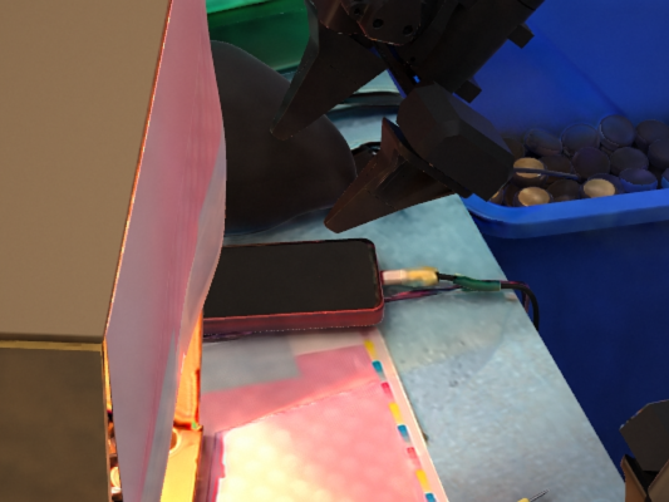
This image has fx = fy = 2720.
Is the cable plug @ (404, 276) less than 4 feet from the camera? (Y/N) -> N
Pixel (212, 4) is further than pixel (442, 18) by how much (feet)? -> 1.5
Pixel (92, 385) or the phone @ (251, 272), which one's closer? -> pixel (92, 385)
So how far away from us is pixel (239, 336) in this picture (feet)? -> 5.7
